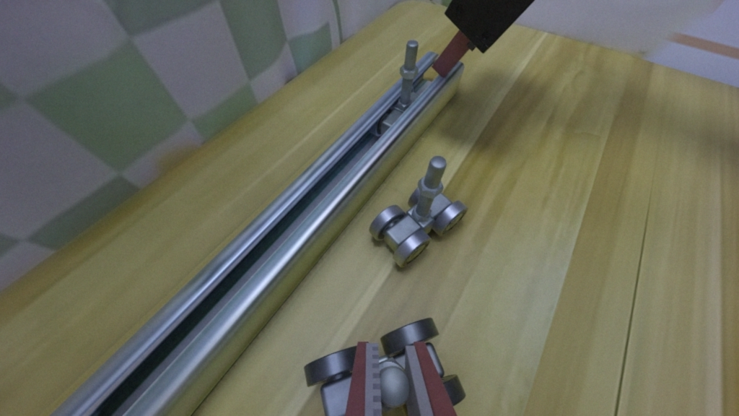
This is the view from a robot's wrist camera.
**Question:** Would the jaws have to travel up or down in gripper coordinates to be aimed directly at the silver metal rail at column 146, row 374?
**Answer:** down

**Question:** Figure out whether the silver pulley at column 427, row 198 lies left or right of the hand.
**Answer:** right

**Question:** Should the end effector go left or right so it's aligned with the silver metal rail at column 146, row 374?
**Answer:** left

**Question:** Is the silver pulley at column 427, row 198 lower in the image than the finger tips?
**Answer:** no

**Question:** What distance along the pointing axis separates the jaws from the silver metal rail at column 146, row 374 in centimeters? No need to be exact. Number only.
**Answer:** 9

